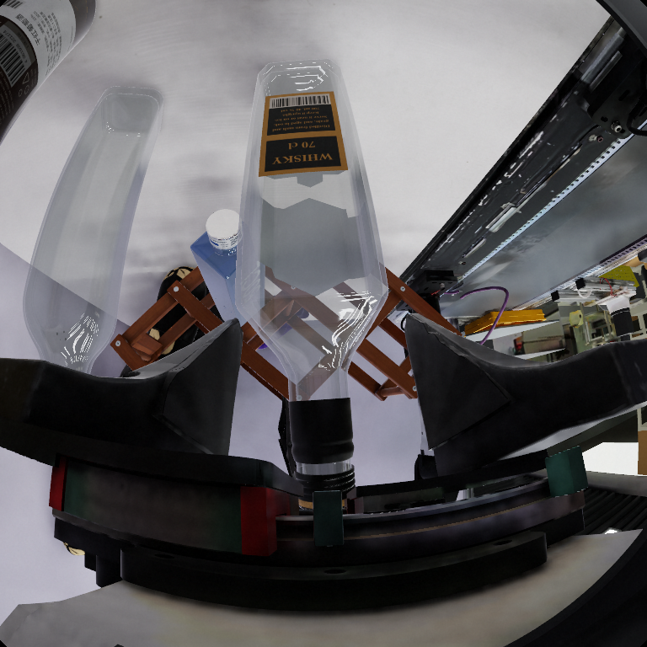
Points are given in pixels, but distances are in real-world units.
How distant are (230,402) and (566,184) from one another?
0.454 meters

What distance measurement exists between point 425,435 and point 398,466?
35.4 cm

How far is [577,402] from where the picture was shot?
0.044 metres

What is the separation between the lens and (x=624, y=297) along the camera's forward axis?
2.181 feet

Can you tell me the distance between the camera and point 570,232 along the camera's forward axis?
1.374ft

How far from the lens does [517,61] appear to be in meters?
0.152

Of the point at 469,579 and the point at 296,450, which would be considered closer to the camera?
the point at 469,579

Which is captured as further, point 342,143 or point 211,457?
point 342,143

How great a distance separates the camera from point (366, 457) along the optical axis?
85.9 cm

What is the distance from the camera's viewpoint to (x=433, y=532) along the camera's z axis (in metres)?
0.030

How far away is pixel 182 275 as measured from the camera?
0.481 m

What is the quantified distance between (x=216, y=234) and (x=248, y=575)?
0.276 m

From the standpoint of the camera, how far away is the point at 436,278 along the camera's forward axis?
0.562 m

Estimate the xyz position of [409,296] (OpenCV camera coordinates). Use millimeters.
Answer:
(121, -39, 429)

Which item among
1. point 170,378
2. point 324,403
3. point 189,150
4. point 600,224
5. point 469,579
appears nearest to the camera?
point 469,579

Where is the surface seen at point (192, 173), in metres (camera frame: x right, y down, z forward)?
(-0.137, -0.157, 0.280)

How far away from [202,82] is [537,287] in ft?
2.841
